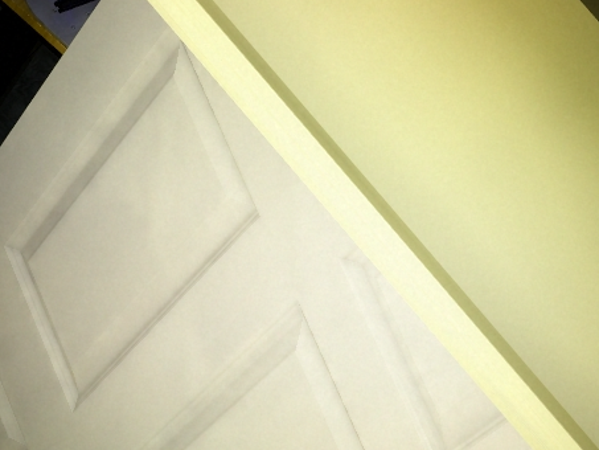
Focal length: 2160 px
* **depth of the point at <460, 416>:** 7 feet
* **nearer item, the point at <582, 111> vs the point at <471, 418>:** The point at <582, 111>
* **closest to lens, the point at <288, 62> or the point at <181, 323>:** The point at <288, 62>
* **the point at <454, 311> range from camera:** 6 feet
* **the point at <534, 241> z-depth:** 6 feet
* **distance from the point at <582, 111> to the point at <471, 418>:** 2 feet
